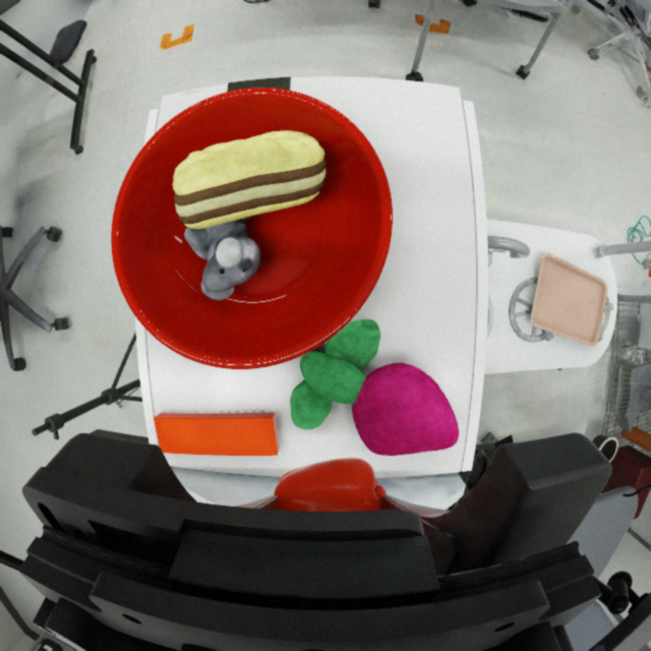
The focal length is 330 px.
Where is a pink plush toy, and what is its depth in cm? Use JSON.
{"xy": [406, 407], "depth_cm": 18.7}
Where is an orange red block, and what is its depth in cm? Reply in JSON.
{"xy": [180, 428], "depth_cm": 21.6}
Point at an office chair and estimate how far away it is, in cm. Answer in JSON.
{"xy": [7, 297], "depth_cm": 90.7}
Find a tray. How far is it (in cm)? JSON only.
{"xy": [569, 316], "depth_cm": 57.0}
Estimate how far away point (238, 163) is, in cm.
14.6
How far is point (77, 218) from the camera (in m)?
1.020
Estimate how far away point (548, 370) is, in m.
1.043
